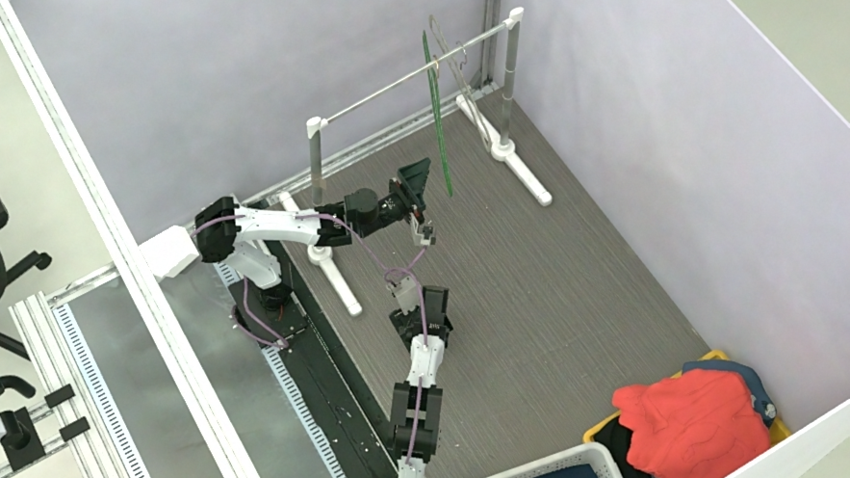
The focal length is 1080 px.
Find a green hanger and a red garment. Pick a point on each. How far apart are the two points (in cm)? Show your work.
Green hanger: at (435, 101), depth: about 231.0 cm
Red garment: at (724, 432), depth: about 218.6 cm
Gap in the image plane: about 89.2 cm
Depth gap = 231.0 - 218.6 = 12.4 cm
Total distance = sqrt(gap in the image plane^2 + depth gap^2) = sqrt(89.2^2 + 12.4^2) = 90.1 cm
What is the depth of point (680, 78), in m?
2.008
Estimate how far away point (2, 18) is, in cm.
174.5
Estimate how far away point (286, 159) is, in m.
2.713
